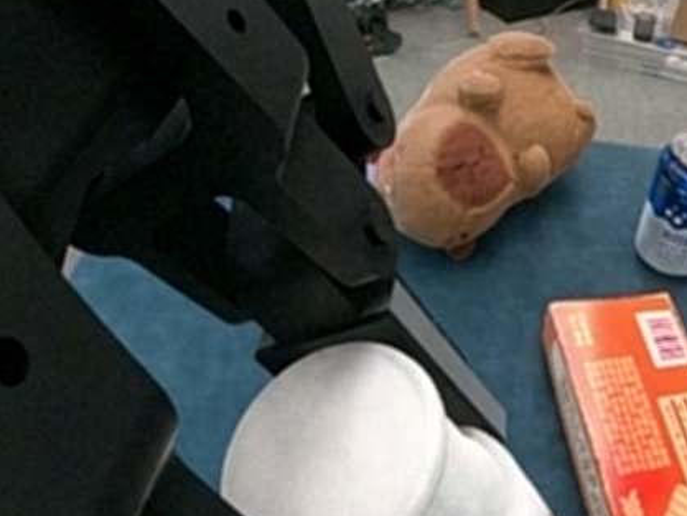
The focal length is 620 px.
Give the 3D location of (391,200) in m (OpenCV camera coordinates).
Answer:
(0.035, -0.043, 0.461)

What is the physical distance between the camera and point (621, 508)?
285 mm

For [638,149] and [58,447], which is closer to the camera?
[58,447]

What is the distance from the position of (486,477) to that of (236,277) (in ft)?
0.130

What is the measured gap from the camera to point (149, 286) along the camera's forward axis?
52.6 cm

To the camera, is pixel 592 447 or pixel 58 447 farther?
pixel 592 447

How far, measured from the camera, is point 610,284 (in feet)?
1.504

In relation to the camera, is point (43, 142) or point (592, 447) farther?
point (592, 447)

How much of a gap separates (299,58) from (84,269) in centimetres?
55.0

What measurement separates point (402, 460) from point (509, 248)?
0.458 metres

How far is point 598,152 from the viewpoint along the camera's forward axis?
0.571 meters

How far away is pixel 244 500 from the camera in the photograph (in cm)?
7.0

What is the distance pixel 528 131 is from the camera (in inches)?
18.46

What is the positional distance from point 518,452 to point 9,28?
1.265 feet

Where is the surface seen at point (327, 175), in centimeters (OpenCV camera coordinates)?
(-0.2, -0.9, 6.8)

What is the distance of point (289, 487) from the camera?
6.7cm

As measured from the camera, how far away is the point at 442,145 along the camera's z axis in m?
0.430
